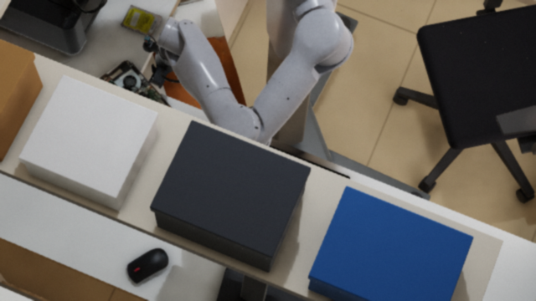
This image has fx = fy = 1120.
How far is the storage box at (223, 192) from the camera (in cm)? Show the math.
True size ≈ 25.2 cm
Endpoints: (167, 169), (291, 221)
Size in pixels = sqrt((291 - 167)^2 + (221 - 169)^2) = 134 px
Distance from the camera = focal length * true size / size in pixels = 1120 * 25.2 / 134 = 210.6 cm
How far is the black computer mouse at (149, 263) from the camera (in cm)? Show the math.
True size ≈ 11.2 cm
Endpoints: (128, 275), (167, 254)
Size in pixels = sqrt((167 - 128)^2 + (275 - 254)^2) = 44 px
Distance from the camera = focal length * true size / size in pixels = 1120 * 11.2 / 44 = 285.1 cm
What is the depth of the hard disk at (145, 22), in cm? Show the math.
True size ≈ 9.7 cm
Endpoints: (125, 15), (157, 27)
Size in pixels = sqrt((157 - 125)^2 + (27 - 15)^2) = 34 px
Distance from the camera = focal length * true size / size in pixels = 1120 * 9.7 / 34 = 319.5 cm
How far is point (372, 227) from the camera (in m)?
2.102
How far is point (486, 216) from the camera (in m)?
3.753
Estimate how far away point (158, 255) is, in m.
2.843
